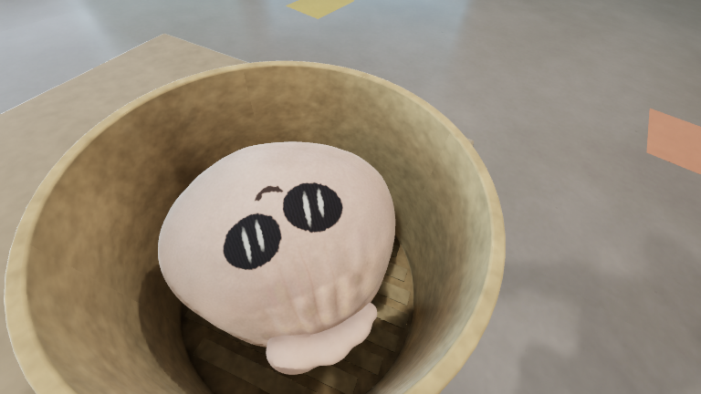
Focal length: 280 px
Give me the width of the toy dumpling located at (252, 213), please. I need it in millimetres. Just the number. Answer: 74
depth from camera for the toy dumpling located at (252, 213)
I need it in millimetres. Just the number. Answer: 85
